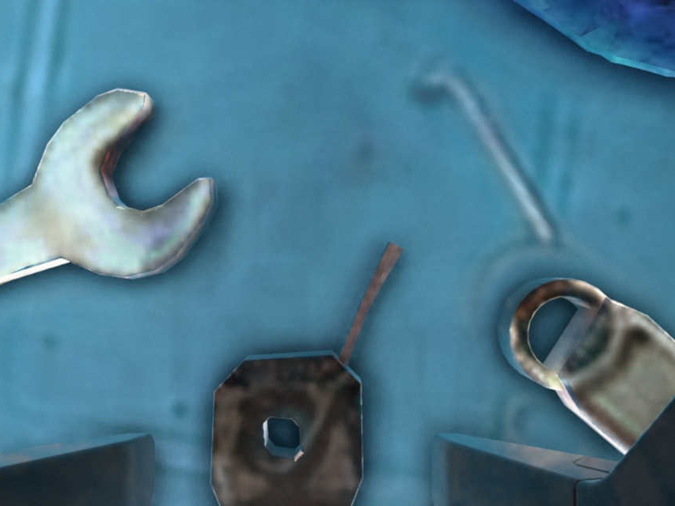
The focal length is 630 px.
Looking through the camera, the adjustable wrench at (616, 349) is about 10 centimeters away.
The camera sees the point at (193, 140) at a depth of 11 centimeters.
The estimated distance from the combination wrench at (17, 244) to the adjustable wrench at (616, 349) is 10 centimeters.
The distance between the lens and the combination wrench at (17, 244) is 11 centimeters.
The distance separating the point at (193, 140) and the point at (546, 232) is roughly 7 centimeters.
The point at (546, 232) has a depth from the camera of 11 centimeters.
